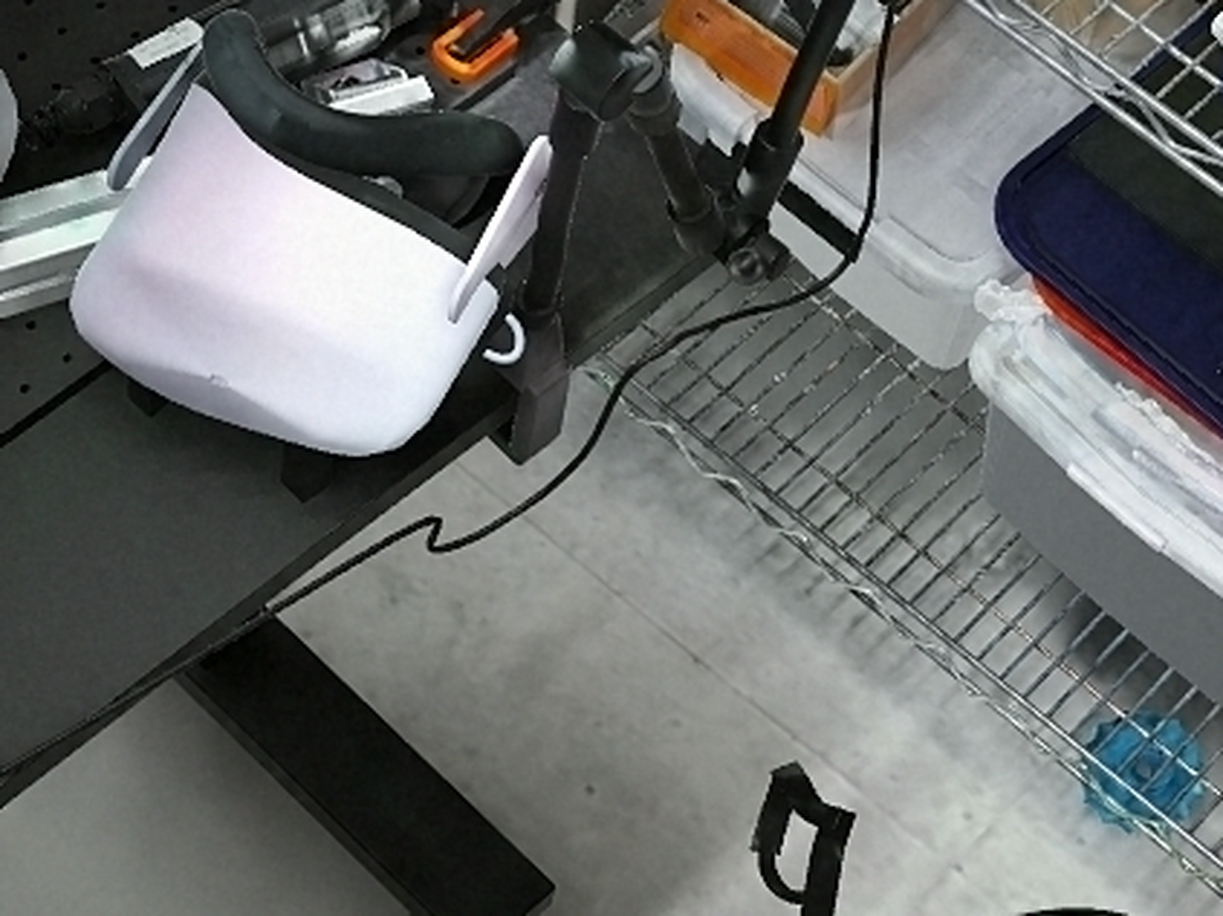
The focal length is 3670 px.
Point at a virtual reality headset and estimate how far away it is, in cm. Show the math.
Pixel: (250, 296)
Edge pixels: (110, 166), (488, 322)
Size in pixels = sqrt((488 - 110)**2 + (322 - 166)**2) = 409 px
Physical size ~ 19.5 cm
Distance from the camera = focal length * physical size / size in pixels = 3670 * 19.5 / 409 = 175.0 cm
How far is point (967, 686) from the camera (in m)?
2.47
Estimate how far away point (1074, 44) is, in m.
2.02
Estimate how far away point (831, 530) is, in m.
2.67
